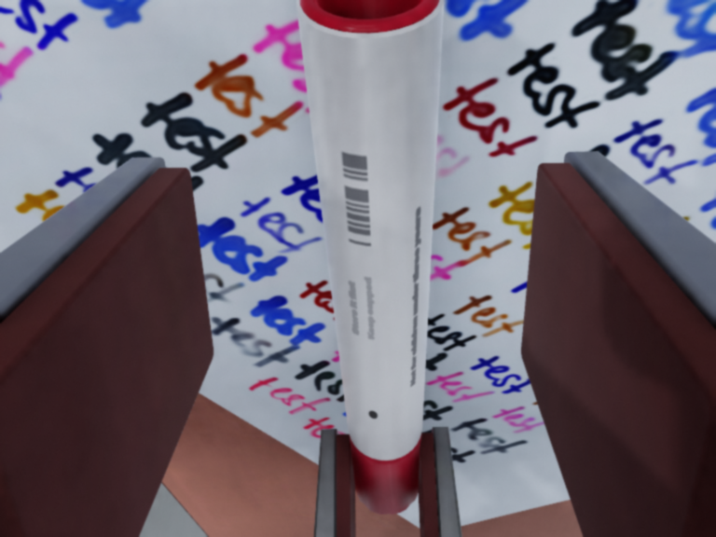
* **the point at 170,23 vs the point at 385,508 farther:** The point at 385,508
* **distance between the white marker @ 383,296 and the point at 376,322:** 0.7 centimeters
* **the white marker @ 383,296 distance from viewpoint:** 10.4 centimeters
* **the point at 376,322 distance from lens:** 10.9 centimeters
